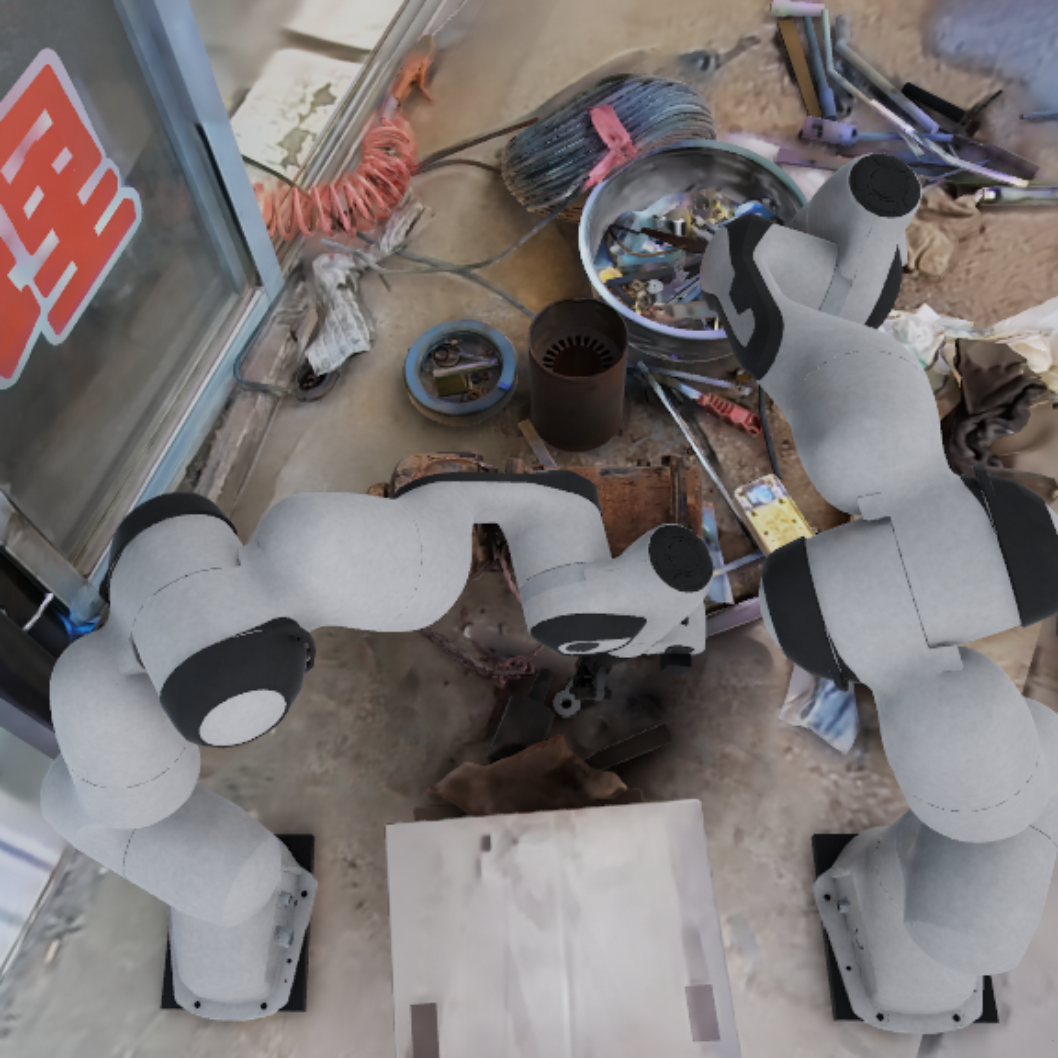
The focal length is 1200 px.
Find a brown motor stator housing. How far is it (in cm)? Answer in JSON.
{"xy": [574, 348], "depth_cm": 162.4}
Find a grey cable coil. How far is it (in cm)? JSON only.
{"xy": [570, 136], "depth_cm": 168.7}
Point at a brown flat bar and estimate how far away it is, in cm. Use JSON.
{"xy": [796, 59], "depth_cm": 193.7}
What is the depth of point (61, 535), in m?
1.67
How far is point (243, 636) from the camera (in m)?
0.87
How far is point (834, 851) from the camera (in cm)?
140.0
